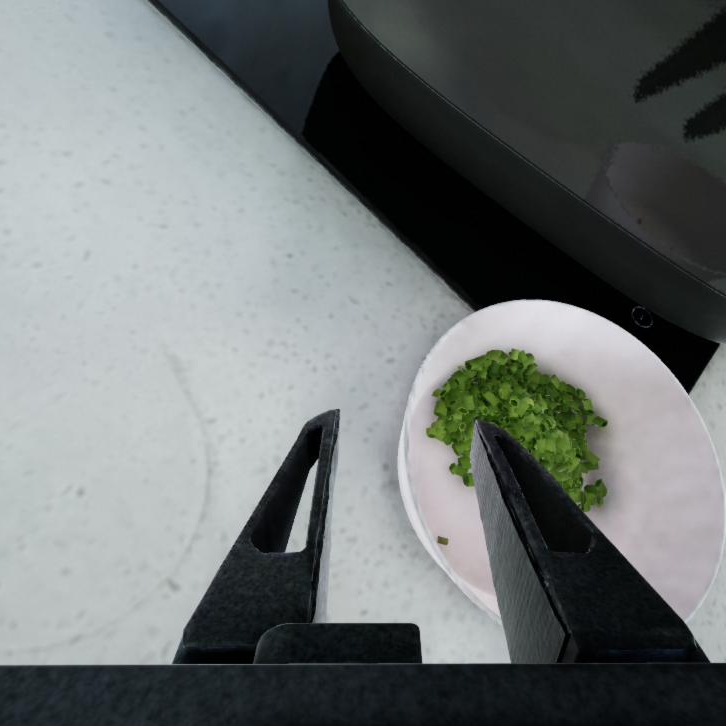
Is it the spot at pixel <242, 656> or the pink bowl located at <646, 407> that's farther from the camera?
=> the pink bowl located at <646, 407>
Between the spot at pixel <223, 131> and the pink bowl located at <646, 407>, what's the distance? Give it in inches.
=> 9.4 in
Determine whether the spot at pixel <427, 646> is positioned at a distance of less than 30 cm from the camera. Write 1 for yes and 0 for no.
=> 1
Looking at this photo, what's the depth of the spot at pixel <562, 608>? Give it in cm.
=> 6.1 cm
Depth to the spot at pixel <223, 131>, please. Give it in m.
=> 0.230 m
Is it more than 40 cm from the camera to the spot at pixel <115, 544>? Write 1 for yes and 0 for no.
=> 0
